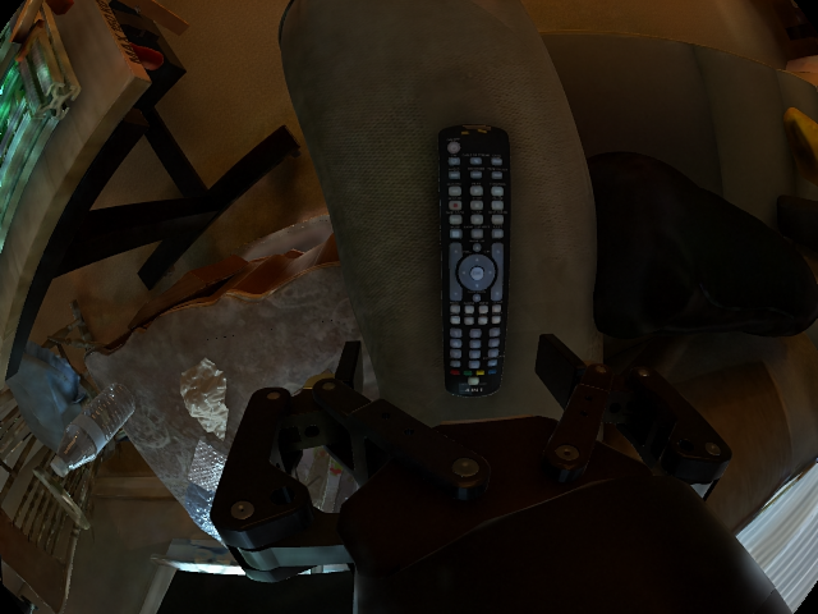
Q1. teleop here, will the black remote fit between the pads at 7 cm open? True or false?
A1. True

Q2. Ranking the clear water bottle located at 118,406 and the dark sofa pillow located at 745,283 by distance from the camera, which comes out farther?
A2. The clear water bottle

